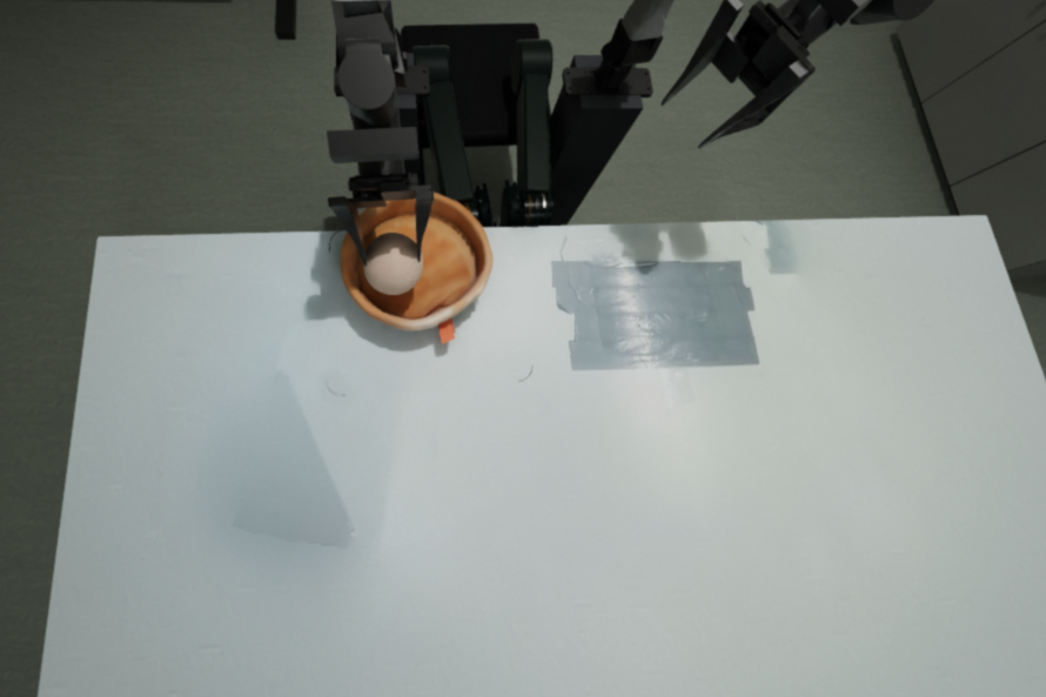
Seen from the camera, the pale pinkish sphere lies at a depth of 56.6 centimeters.
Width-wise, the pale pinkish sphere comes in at 7.7 centimeters.
